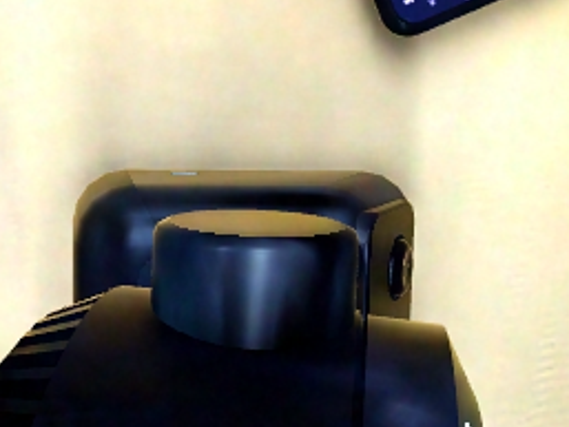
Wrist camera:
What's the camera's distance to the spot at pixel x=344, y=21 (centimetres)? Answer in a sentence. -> The depth of the spot at pixel x=344, y=21 is 39.0 cm.
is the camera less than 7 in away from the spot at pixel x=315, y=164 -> no
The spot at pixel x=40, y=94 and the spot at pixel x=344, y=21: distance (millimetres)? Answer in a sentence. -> The spot at pixel x=40, y=94 and the spot at pixel x=344, y=21 are 115 mm apart.
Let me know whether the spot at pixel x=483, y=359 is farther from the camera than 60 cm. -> no
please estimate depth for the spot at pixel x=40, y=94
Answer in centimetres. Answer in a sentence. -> The spot at pixel x=40, y=94 sits 38.8 cm from the camera.
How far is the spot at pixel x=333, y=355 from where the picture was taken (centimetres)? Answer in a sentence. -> The spot at pixel x=333, y=355 has a depth from the camera of 20.1 cm.
